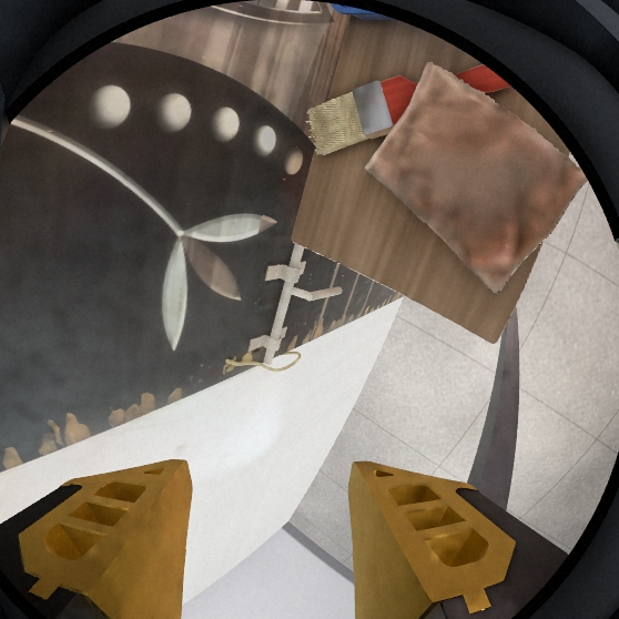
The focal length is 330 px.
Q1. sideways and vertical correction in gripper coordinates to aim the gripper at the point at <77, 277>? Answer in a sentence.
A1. The in-plane displacement from the gripper axis to the point at <77, 277> amounts to 190 mm left and 23 mm up.

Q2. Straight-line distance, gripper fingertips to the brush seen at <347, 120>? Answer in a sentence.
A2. The brush seen at <347, 120> is 283 mm away.

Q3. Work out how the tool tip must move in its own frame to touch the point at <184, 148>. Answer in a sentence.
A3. The fingertips will meet the point at <184, 148> after a gripper-frame move of 93 mm left, 142 mm up and 257 mm forward.

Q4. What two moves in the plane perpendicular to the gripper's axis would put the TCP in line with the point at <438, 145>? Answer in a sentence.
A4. The in-plane displacement from the gripper axis to the point at <438, 145> amounts to 117 mm right and 129 mm up.

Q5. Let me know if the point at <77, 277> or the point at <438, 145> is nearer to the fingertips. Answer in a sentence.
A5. Closest is the point at <438, 145>.

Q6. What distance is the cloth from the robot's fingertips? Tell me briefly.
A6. 220 mm from the fingertips.

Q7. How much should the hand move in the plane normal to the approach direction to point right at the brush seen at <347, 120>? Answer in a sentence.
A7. The gripper should go 64 mm right and 160 mm up.

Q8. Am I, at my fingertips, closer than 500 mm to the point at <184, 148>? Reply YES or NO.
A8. YES

